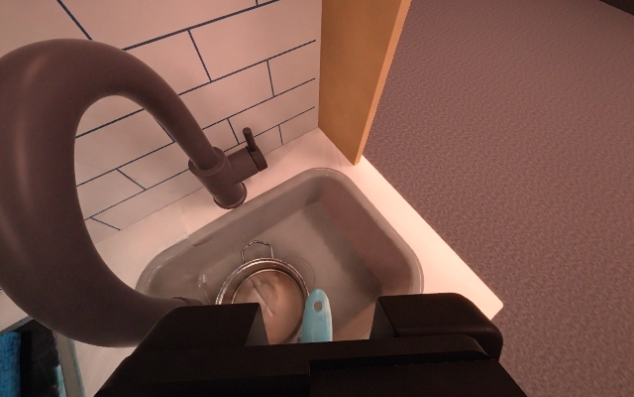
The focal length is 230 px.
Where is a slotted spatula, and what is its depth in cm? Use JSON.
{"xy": [313, 320], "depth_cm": 13.9}
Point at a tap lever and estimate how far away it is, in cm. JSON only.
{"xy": [246, 131], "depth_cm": 19.9}
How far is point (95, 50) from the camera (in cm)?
8.5
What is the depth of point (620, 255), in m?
0.888
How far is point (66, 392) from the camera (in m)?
0.177
